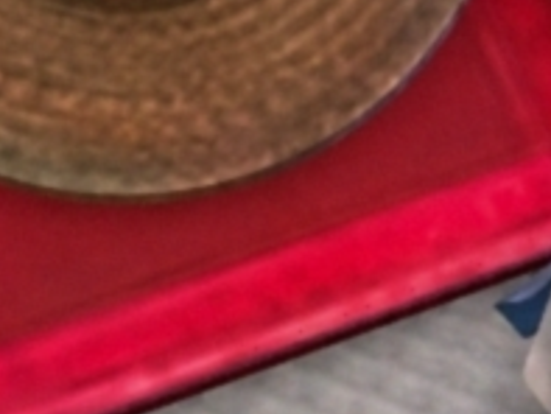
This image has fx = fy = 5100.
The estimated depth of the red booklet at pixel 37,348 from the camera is 1.009 m.
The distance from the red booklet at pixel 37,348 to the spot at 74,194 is 0.033 m.
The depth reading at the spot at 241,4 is 1.034 m.
